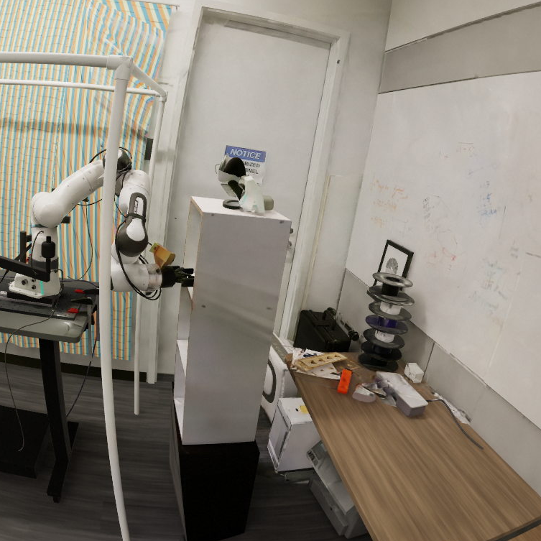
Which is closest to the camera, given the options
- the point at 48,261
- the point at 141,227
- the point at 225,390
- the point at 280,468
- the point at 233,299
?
the point at 48,261

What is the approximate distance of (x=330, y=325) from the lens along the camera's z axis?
2575 millimetres

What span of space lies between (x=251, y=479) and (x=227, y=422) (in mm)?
303

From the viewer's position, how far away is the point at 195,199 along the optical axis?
55.48 inches

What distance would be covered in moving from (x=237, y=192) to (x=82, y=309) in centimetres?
79.5

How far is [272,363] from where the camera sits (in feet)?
8.248

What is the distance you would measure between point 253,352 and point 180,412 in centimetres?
50.9

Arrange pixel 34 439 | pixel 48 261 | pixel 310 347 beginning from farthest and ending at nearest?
pixel 310 347, pixel 34 439, pixel 48 261

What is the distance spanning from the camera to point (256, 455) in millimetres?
1493

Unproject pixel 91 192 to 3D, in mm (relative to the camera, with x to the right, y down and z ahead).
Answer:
(-701, -293, 1438)

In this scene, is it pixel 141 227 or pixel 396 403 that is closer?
pixel 141 227

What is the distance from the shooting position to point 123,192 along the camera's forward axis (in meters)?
1.333

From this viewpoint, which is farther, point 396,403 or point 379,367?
point 379,367

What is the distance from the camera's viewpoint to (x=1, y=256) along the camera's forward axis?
977mm

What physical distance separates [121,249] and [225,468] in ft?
3.123

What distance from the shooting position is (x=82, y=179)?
4.542 ft

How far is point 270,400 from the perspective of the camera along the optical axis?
2.556 meters

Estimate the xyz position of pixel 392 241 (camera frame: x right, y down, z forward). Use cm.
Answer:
(67.6, -15.4, 214.4)

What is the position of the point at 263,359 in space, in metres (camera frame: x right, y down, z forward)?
(-0.027, 0.323, 1.432)

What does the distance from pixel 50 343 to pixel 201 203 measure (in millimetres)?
905

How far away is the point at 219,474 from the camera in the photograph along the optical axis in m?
1.481

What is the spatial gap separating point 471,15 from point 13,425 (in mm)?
3092
